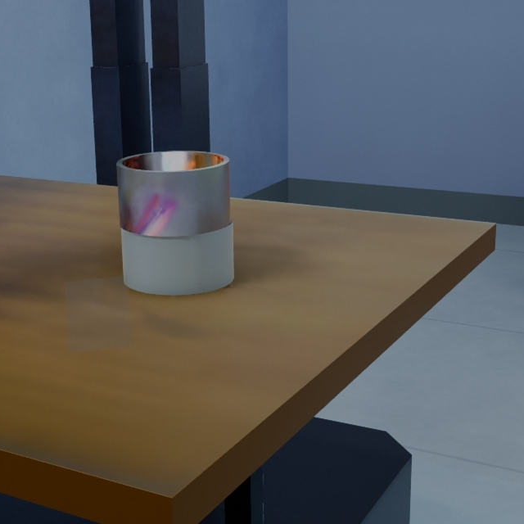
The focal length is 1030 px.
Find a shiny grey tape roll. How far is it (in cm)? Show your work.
Location: (167, 195)
Opposite edges: (118, 196), (229, 190)
Size in pixels = √((229 - 118)² + (196 - 190)²) = 111 px
Actual size ≈ 8.2 cm
Distance = focal length · actual size / size in pixels = 1030 · 8.2 / 111 = 76.1 cm
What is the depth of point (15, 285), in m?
0.797
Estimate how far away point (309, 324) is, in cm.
68.8
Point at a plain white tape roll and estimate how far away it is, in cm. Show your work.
Location: (208, 267)
Opposite edges: (122, 265), (233, 253)
Size in pixels = √((233 - 122)² + (265 - 253)²) = 112 px
Actual size ≈ 8.3 cm
Distance = focal length · actual size / size in pixels = 1030 · 8.3 / 112 = 76.3 cm
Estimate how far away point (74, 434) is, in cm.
54.0
